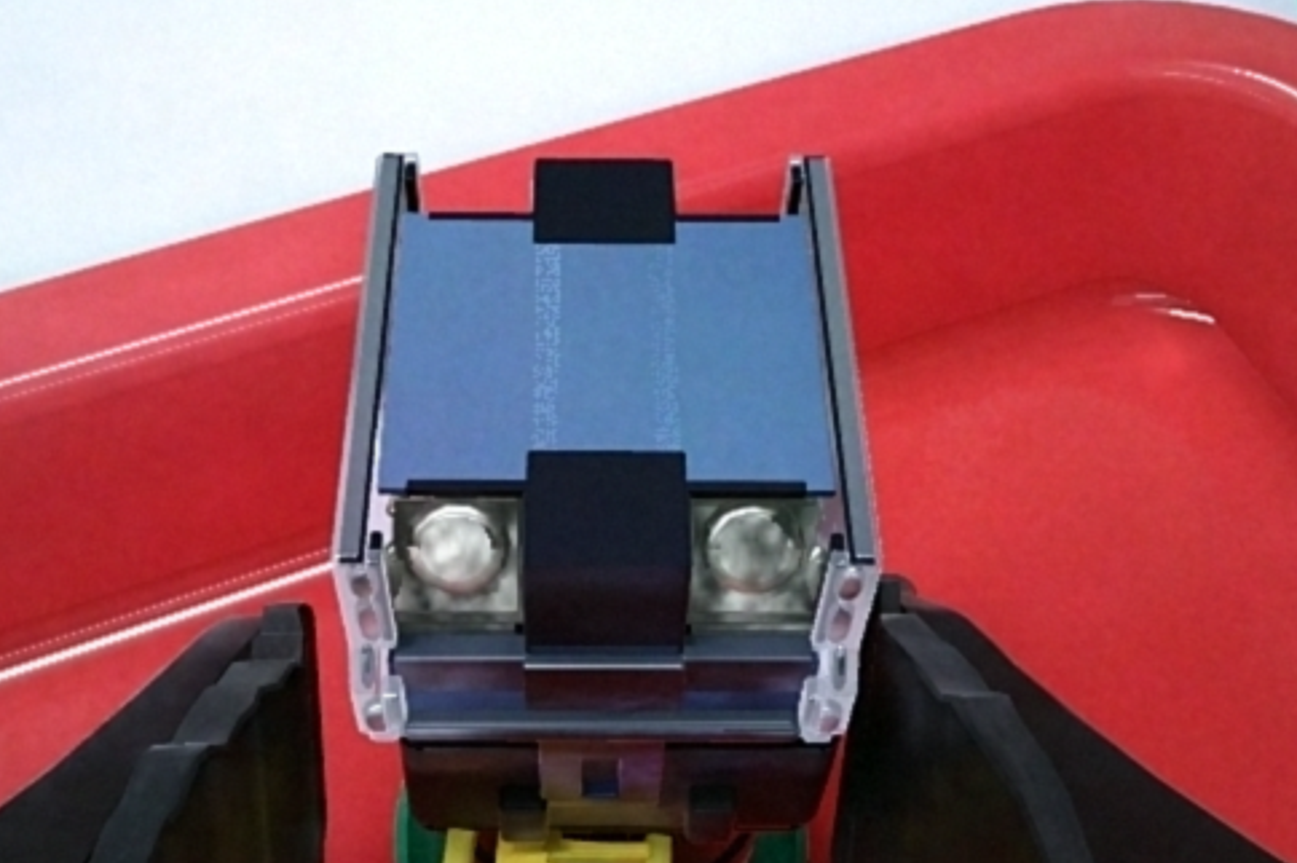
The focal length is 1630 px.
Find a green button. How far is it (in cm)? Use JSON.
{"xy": [625, 797], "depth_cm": 10.5}
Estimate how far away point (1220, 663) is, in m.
0.169
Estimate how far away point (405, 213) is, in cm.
10.0
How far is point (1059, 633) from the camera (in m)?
0.171
